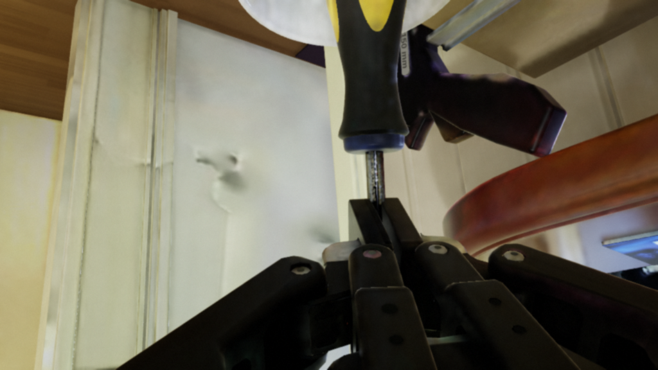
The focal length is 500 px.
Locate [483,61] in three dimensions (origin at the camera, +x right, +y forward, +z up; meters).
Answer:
(0.175, 0.568, 0.139)

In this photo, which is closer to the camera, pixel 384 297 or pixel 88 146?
pixel 384 297

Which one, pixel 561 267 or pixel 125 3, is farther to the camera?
pixel 125 3

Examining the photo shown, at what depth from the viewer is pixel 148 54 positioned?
5.229 feet

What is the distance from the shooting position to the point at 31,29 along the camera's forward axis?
5.616ft

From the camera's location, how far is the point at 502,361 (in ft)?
0.277

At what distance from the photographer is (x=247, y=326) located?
10.0cm

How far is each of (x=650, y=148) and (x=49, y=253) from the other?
1419 millimetres

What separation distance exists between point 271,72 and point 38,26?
2.618ft

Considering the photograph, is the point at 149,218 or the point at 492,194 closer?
the point at 492,194

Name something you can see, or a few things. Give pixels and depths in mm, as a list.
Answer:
- grey strip (478, 18): 348 mm

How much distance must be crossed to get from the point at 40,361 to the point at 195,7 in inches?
45.04

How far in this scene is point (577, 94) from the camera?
47.4 cm

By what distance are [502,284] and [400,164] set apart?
55.3 cm

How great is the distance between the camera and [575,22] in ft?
1.217

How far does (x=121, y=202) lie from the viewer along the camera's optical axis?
1399 mm

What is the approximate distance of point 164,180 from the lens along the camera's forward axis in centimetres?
146.8

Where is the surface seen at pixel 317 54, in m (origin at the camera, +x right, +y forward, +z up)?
(-0.044, 1.967, 0.510)
